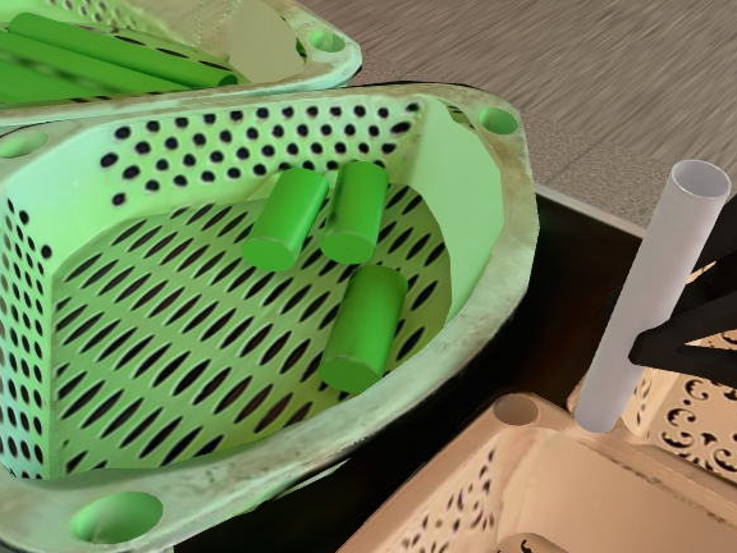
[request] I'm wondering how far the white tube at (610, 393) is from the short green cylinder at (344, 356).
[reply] 0.137 metres
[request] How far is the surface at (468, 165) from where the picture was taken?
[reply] 0.580 metres
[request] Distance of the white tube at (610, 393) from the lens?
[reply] 0.384 metres
